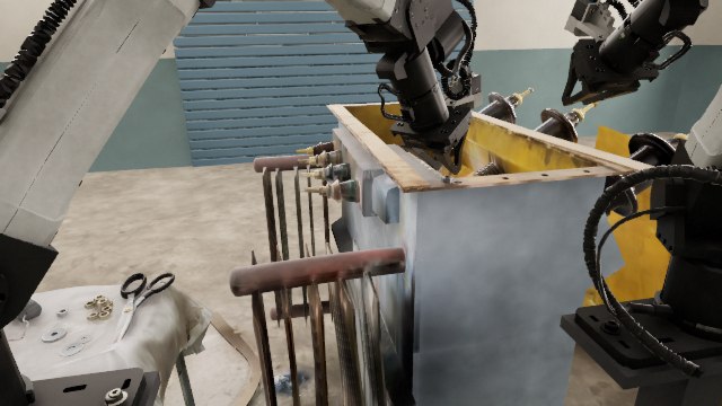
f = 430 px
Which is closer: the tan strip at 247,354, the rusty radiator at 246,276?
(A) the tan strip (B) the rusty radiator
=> (B)
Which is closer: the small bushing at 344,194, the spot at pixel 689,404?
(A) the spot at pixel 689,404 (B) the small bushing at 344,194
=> (A)
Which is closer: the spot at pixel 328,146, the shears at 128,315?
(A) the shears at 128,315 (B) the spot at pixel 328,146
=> (A)
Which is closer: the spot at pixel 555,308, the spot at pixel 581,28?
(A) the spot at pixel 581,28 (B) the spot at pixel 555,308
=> (A)
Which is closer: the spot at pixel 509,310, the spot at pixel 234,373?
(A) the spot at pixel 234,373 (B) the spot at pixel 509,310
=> (B)
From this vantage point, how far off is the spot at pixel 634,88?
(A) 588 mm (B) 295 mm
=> (A)
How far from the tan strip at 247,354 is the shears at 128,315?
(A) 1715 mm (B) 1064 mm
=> (B)
